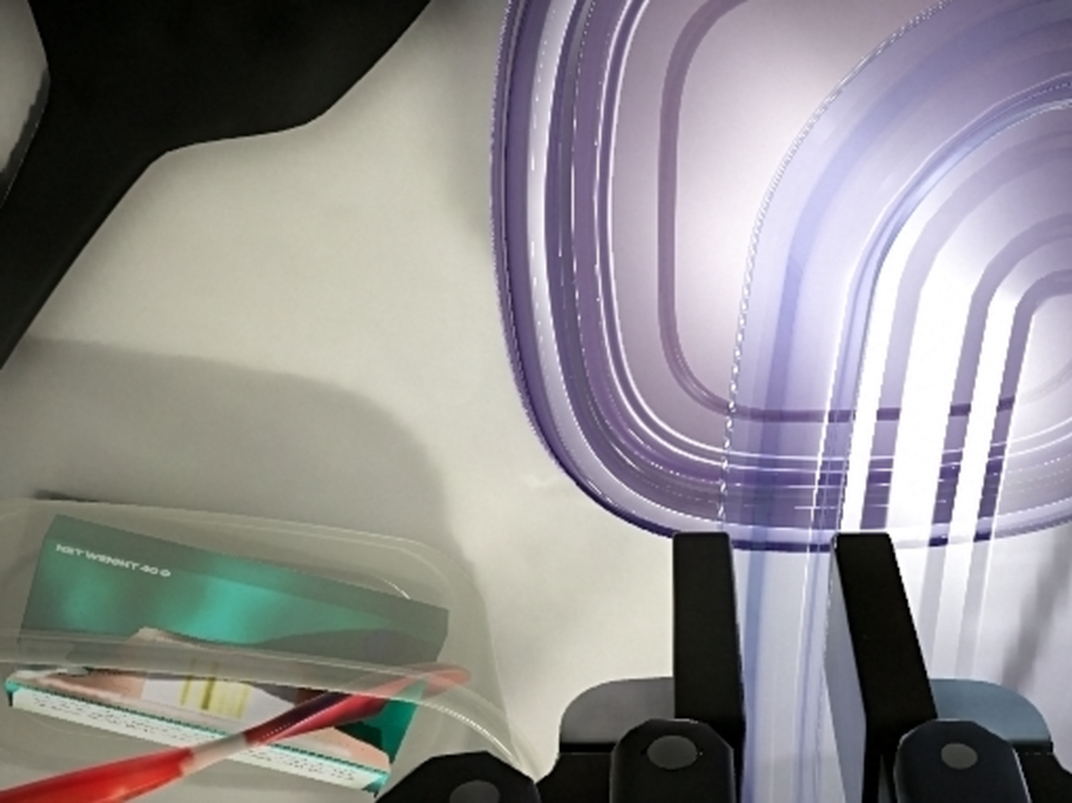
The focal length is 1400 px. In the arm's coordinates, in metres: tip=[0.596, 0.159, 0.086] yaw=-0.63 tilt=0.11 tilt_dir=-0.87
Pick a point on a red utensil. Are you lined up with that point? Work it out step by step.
Red utensil: pixel (85, 785)
Spot straight below the gripper: (667, 215)
Gap right in the image: about -0.126 m
Gap up in the image: about -0.101 m
Image right, in the arm's axes = (cos(yaw), sin(yaw)) = (cos(-0.63), sin(-0.63)) = (0.808, -0.589)
Image up, in the arm's axes = (-sin(yaw), cos(yaw)) = (0.589, 0.808)
Move = gap right * image right + gap up * image up = -0.126 * (0.808, -0.589) + (-0.101) * (0.589, 0.808) = (-0.161, -0.007) m
New position = tip + move = (0.596, 0.159) + (-0.161, -0.007) = (0.435, 0.152) m
Distance to move = sqrt((-0.161)^2 + (-0.007)^2) = 0.161 m
Lined up (within 0.02 m)? 0.161 >= 0.02, so no
